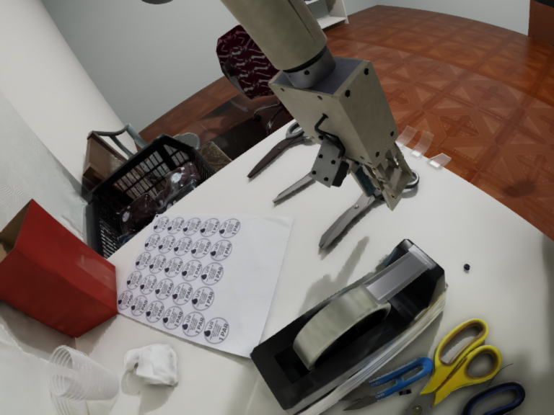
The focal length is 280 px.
Estimate how far from the lens the blue thread snips @ 425,362 is. 9.1 inches
Estimate how far from the lens the surface at 122,317 is. 15.5 inches
Estimate how far from the lens the surface at 28,141 is. 24.5 inches
Estimate how far from the lens the tape dispenser @ 327,372 is. 7.5 inches
Estimate how far from the lens the crumpled white tissue @ 151,364 is. 11.2 inches
Estimate how far from the lens the red box @ 71,287 is. 12.8 inches
